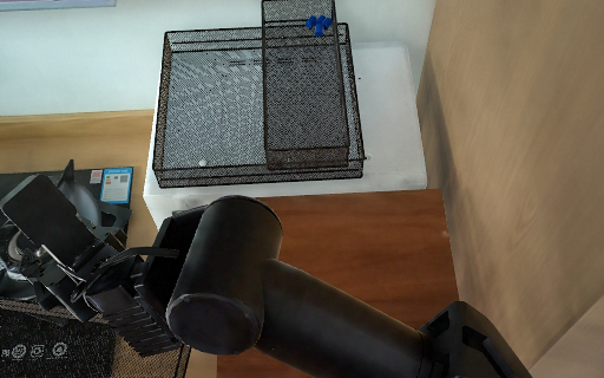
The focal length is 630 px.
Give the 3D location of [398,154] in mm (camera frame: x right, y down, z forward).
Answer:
(144, -52, 941)

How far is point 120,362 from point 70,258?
0.318 m

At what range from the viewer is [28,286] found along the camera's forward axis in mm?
1031

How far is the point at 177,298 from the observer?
47.2 cm

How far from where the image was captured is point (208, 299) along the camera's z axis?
0.469m

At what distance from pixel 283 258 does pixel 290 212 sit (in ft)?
0.221

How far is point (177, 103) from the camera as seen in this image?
997mm

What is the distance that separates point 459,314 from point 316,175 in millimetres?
407

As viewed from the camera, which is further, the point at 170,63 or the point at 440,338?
the point at 170,63

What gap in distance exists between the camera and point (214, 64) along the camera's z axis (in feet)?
3.414

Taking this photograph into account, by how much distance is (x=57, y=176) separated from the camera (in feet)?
3.924

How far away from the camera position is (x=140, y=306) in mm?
522

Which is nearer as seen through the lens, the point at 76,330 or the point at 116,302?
the point at 116,302

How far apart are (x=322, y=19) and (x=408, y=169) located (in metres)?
0.284

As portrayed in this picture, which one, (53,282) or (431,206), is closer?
(53,282)

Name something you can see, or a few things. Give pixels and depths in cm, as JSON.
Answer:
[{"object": "black mesh drawer", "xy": [321, 138], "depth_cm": 89.6}]

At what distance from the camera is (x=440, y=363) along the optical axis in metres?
0.531

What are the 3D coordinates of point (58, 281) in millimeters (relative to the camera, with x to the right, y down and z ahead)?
(-231, 88, 595)
